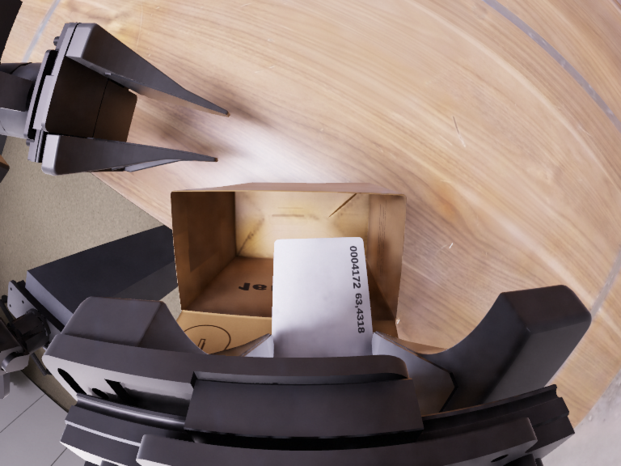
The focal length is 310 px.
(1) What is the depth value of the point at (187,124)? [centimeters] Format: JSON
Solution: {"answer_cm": 33.1}
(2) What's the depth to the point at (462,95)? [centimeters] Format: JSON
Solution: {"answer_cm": 31.2}
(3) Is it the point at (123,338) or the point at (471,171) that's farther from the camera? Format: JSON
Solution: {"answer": "point at (471,171)"}
